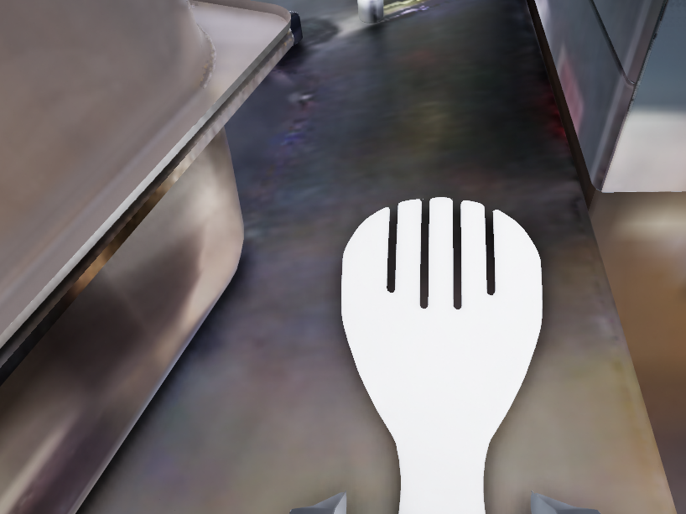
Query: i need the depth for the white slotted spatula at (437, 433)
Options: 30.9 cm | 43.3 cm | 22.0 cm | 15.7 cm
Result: 22.0 cm
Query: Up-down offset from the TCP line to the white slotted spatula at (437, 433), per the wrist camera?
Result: 1.6 cm up
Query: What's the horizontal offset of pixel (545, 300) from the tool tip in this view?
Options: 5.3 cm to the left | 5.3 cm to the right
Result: 5.3 cm to the right
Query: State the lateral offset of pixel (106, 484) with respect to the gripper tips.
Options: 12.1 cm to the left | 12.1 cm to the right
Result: 12.1 cm to the left
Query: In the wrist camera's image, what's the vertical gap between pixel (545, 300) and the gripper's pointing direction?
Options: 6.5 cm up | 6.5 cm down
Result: 6.5 cm up
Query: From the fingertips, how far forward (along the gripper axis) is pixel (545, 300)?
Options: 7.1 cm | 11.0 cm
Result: 7.1 cm
